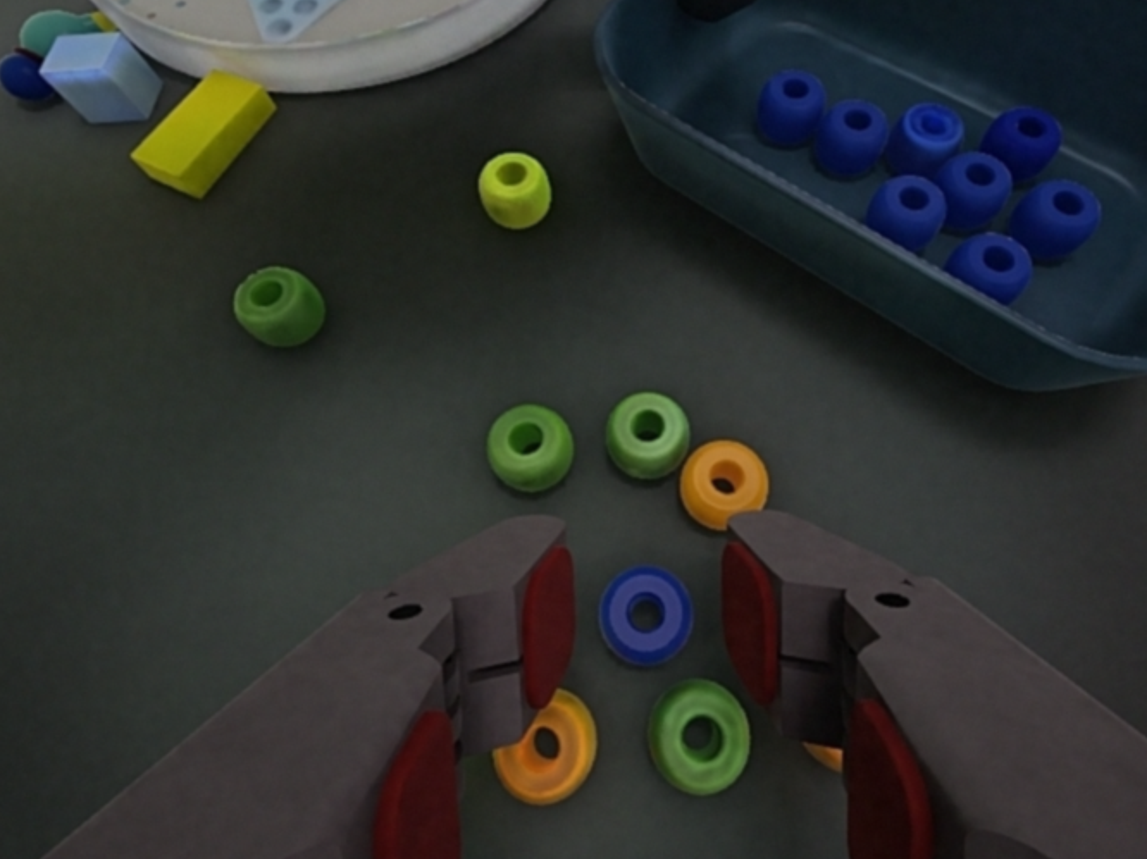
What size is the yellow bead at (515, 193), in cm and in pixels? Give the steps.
Real size ≈ 3.0 cm
Opposite edges: (505, 153), (524, 227)
Size in the image = sqrt((524 - 505)^2 + (227 - 153)^2) = 76 px
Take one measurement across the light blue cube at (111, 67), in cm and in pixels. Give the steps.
Real size ≈ 3.8 cm
Opposite edges: (73, 106), (133, 46)
Size in the image = sqrt((133 - 73)^2 + (106 - 46)^2) = 85 px
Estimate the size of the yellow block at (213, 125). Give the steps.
Real size ≈ 6.1 cm
Opposite edges: (160, 182), (255, 82)
Size in the image = sqrt((255 - 160)^2 + (182 - 82)^2) = 138 px
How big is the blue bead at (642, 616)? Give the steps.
Real size ≈ 2.7 cm
Opposite edges: (599, 616), (692, 616)
Size in the image = 692 - 599 = 93 px
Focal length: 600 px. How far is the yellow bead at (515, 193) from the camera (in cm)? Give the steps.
Distance = focal length * real size / size in the image = 600 * 3.0 / 76 = 23.7 cm
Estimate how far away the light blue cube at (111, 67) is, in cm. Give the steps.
Distance = focal length * real size / size in the image = 600 * 3.8 / 85 = 26.8 cm
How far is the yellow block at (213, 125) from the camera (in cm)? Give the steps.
Distance = focal length * real size / size in the image = 600 * 6.1 / 138 = 26.5 cm
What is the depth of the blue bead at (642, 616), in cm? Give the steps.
Distance = focal length * real size / size in the image = 600 * 2.7 / 93 = 17.4 cm
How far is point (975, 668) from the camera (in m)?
0.087
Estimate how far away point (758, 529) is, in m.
0.150
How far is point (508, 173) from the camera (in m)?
0.248
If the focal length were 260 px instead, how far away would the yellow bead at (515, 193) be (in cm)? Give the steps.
Distance = focal length * real size / size in the image = 260 * 3.0 / 76 = 10.3 cm
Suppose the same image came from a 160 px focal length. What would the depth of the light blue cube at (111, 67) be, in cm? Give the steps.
Distance = focal length * real size / size in the image = 160 * 3.8 / 85 = 7.2 cm
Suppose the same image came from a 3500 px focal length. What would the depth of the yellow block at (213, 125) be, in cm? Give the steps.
Distance = focal length * real size / size in the image = 3500 * 6.1 / 138 = 154.7 cm
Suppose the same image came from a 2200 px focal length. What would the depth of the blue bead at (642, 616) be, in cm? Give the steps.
Distance = focal length * real size / size in the image = 2200 * 2.7 / 93 = 63.9 cm
